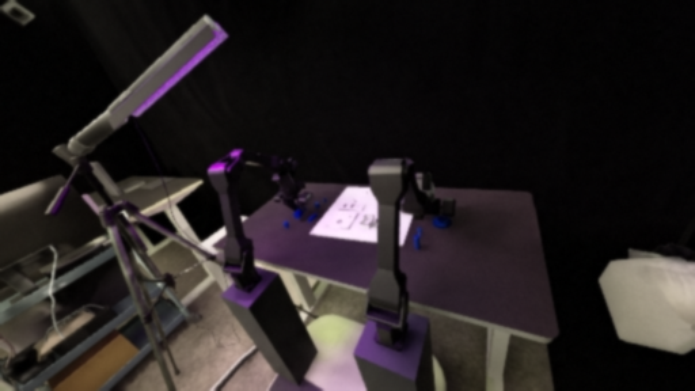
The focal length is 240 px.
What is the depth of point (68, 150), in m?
0.676
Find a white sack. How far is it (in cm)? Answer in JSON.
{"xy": [652, 296], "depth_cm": 92.5}
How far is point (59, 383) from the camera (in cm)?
120.5
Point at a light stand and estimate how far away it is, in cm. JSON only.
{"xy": [193, 42], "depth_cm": 57.8}
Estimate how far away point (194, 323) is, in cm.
171.9
